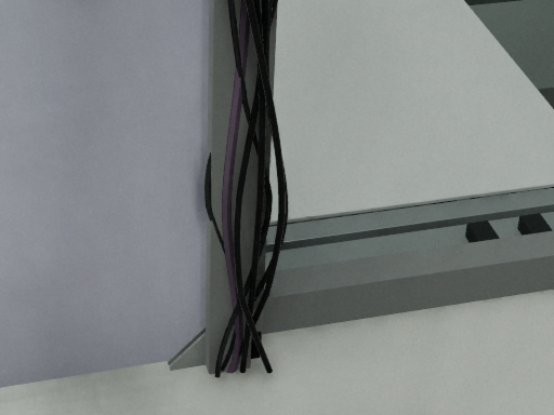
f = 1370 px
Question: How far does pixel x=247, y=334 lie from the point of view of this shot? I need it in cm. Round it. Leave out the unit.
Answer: 81

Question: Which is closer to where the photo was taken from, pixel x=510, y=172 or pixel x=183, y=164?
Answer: pixel x=183, y=164

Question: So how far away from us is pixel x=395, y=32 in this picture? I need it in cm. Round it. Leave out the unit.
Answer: 119

